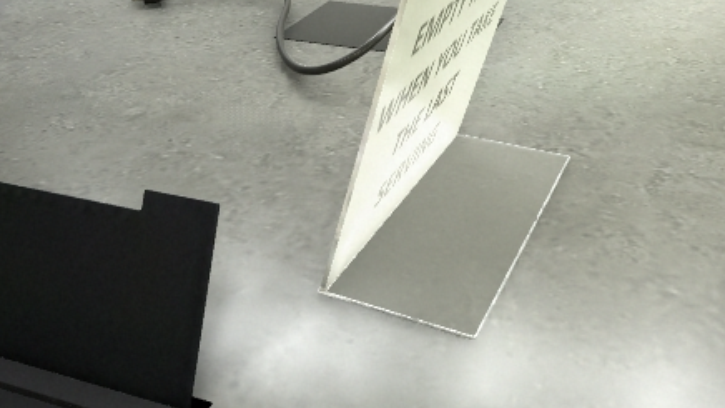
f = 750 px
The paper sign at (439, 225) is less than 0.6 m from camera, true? Yes.
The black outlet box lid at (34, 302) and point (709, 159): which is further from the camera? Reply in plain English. From the camera's viewpoint, the farther of the black outlet box lid at (34, 302) and point (709, 159) is point (709, 159).
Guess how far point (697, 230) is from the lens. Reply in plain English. Along the camera's viewing axis, point (697, 230) is 0.446 m out.
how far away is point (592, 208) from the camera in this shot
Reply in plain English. Point (592, 208) lies at roughly 0.469 m from the camera.
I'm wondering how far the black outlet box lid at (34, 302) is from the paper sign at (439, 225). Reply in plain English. The direct distance between the paper sign at (439, 225) and the black outlet box lid at (34, 302) works out to 0.224 m.
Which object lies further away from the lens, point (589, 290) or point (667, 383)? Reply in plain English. Between point (589, 290) and point (667, 383), the more distant from the lens is point (589, 290).
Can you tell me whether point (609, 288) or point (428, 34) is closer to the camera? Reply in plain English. For point (609, 288) versus point (428, 34), closer to the camera is point (428, 34).
